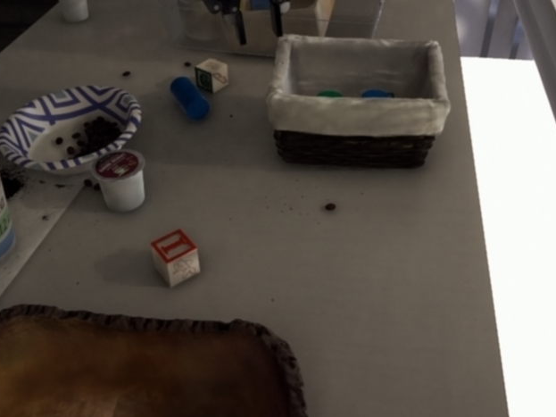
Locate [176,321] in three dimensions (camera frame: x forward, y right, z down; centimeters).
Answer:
(42.8, -7.0, 7.8)

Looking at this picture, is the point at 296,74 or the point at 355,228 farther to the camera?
the point at 296,74

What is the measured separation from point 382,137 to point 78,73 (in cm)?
44.2

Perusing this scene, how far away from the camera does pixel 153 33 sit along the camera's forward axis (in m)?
0.896

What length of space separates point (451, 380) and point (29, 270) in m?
0.364

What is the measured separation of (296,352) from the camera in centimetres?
47.2

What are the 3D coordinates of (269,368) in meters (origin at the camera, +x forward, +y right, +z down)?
(0.405, -0.006, 0.104)

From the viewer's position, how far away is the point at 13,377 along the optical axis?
430mm

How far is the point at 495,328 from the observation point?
0.484 meters

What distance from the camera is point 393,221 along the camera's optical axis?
577 mm

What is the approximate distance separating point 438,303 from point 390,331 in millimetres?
52

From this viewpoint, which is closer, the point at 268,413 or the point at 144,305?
the point at 268,413

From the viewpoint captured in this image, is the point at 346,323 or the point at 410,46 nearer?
the point at 346,323

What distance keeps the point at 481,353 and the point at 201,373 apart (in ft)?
0.693

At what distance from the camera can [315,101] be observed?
1.906 ft

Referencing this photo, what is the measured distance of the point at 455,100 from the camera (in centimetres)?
73.7

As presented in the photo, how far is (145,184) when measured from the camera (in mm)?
628
